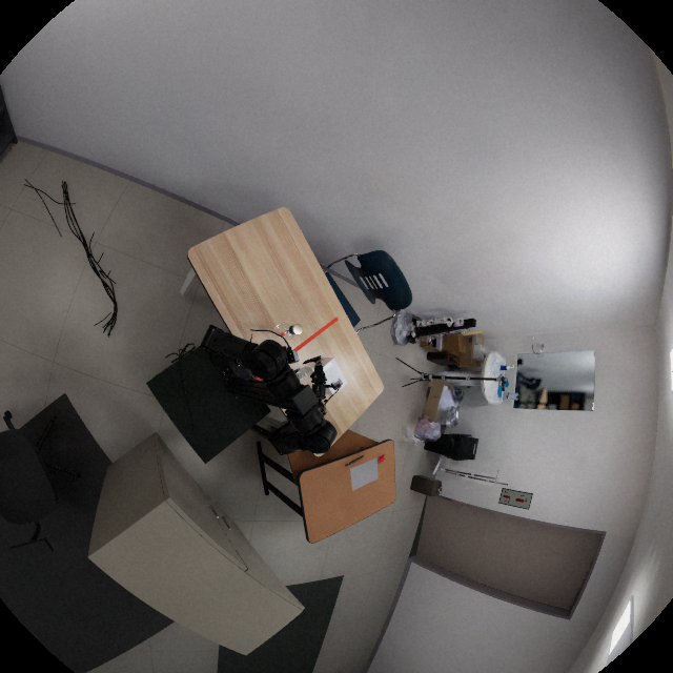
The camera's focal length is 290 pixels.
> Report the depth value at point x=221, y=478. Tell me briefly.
Along the camera's viewing axis, point x=221, y=478 is 178.0 cm out.
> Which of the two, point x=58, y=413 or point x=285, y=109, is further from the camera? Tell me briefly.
Comparing point x=285, y=109 and point x=58, y=413, the more distant object is point x=58, y=413.
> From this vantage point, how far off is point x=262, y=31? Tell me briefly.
Point x=262, y=31 appears at a camera distance of 59.9 cm.
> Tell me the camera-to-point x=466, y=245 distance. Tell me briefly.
In camera coordinates, point x=466, y=245 has a depth of 165.3 cm.
